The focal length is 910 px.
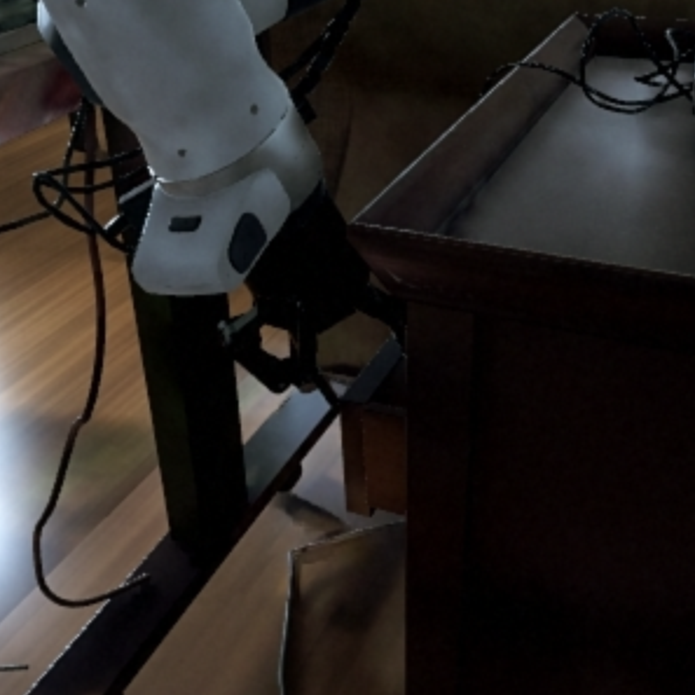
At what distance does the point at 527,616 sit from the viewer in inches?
23.25

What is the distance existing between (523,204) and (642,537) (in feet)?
0.673

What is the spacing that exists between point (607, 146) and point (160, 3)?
33.7 centimetres

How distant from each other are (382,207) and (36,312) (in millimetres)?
1483

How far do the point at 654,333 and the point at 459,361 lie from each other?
109 millimetres

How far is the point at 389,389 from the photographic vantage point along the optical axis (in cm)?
64.0

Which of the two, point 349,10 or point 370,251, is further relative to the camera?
point 349,10

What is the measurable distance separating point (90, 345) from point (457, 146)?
127.4 centimetres

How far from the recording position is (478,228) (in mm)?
519

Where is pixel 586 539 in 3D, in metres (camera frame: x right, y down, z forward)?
(0.141, 0.113, 0.539)

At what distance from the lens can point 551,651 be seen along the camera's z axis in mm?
597

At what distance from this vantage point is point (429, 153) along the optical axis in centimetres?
54.5

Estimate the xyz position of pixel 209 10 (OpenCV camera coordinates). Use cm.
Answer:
(-6.6, -16.0, 43.3)

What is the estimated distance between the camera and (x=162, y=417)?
984mm

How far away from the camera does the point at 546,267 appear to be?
0.424m

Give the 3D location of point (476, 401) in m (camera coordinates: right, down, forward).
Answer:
(0.073, 0.031, 0.520)

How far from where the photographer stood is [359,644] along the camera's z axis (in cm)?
109.8

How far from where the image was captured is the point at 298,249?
1.717 ft

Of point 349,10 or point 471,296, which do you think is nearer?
point 471,296

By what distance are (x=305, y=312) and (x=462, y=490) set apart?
147 millimetres
